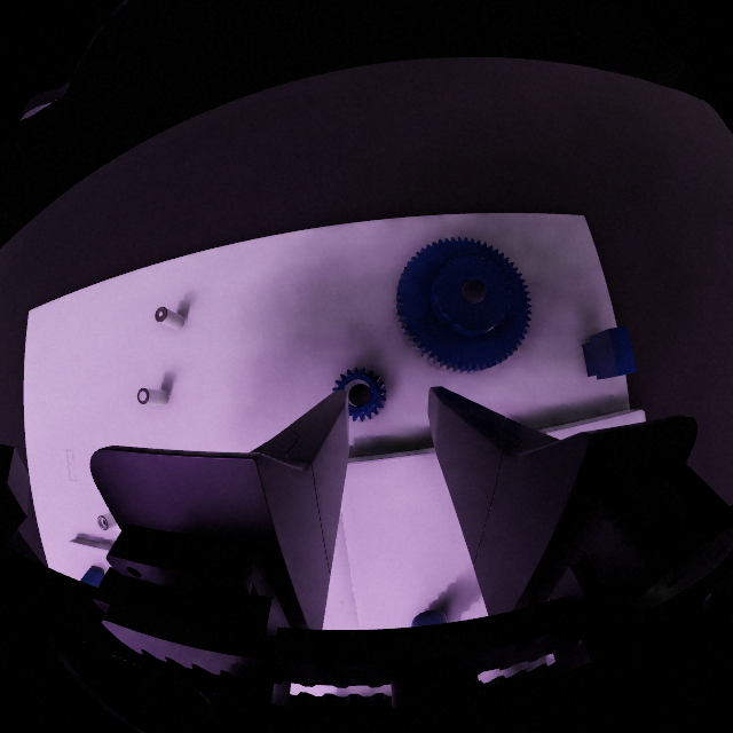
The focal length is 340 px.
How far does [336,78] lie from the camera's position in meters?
0.185

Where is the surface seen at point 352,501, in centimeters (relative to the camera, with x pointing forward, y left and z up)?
(13.0, 0.6, -5.4)

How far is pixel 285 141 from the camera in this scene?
0.178m

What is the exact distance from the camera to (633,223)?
163mm

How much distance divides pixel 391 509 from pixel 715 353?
9.54 inches

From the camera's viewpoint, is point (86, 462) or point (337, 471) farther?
point (86, 462)

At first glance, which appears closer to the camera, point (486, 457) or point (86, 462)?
point (486, 457)

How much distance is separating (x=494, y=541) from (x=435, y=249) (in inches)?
4.84

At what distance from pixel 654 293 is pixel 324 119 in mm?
235

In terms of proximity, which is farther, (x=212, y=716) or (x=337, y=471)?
(x=337, y=471)

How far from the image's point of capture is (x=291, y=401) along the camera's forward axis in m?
0.151

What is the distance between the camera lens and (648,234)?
0.531 ft

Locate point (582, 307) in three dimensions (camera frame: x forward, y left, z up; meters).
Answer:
(0.151, -0.111, 0.030)

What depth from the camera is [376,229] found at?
0.524 ft

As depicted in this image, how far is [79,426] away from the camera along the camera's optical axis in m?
0.153

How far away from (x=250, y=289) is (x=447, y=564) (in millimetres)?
155

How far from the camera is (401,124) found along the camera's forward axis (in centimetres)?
17.6

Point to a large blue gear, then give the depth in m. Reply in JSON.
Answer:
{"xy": [455, 329], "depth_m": 0.137}
